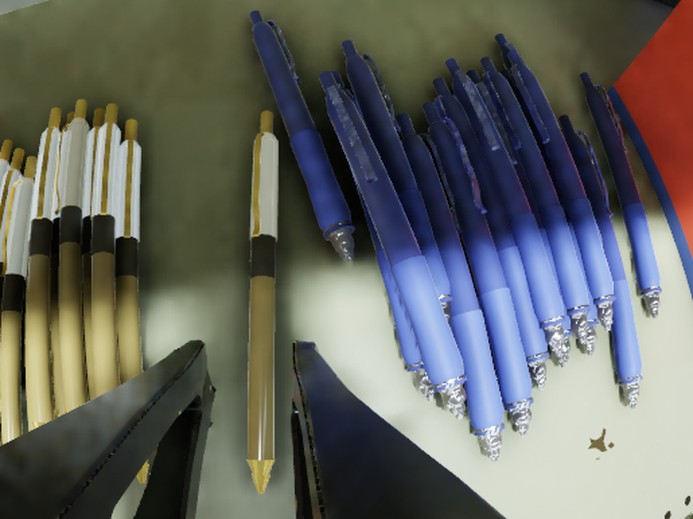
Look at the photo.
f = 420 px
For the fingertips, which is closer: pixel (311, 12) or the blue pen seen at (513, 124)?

closer: the blue pen seen at (513, 124)

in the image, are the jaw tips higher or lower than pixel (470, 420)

In the image, the jaw tips appear higher than pixel (470, 420).

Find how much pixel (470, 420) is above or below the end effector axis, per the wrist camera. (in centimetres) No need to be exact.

Offset is 4 centimeters down.

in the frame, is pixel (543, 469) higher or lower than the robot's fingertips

In the frame, pixel (543, 469) appears lower than the robot's fingertips.

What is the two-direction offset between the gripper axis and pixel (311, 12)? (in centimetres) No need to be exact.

Move 2 centimeters right and 10 centimeters up.

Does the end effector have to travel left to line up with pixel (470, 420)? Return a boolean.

false

